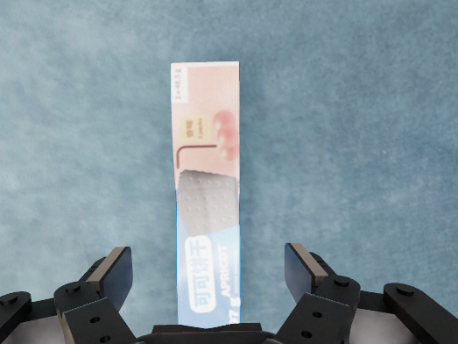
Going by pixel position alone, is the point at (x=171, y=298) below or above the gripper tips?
Below.
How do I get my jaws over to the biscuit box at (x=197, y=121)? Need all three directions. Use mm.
8 millimetres left, then 75 millimetres up, then 68 millimetres forward.
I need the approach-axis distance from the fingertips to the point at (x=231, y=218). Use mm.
Approx. 65 millimetres.
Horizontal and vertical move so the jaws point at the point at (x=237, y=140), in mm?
21 millimetres right, then 61 millimetres up.
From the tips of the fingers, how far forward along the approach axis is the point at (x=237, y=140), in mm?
Approx. 68 millimetres.
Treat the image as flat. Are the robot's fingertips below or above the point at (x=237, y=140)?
Below.
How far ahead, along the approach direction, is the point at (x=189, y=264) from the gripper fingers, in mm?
Approx. 63 millimetres.
